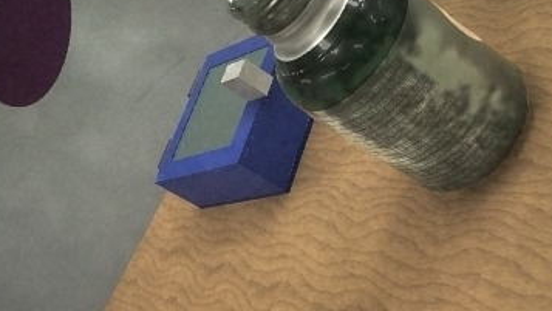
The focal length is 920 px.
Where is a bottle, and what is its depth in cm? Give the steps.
Pixel: (361, 92)
Endpoints: (352, 143), (450, 15)
Size in the image = sqrt((450 - 352)^2 + (143 - 15)^2) = 161 px
Actual size: about 6.5 cm
Depth = focal length * actual size / size in the image = 920 * 6.5 / 161 = 37.1 cm
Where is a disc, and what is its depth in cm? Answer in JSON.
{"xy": [28, 14], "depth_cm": 33.2}
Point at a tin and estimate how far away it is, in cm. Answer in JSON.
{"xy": [257, 123], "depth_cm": 50.6}
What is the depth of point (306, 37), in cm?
34.8
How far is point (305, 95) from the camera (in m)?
0.356
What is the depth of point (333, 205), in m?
0.470
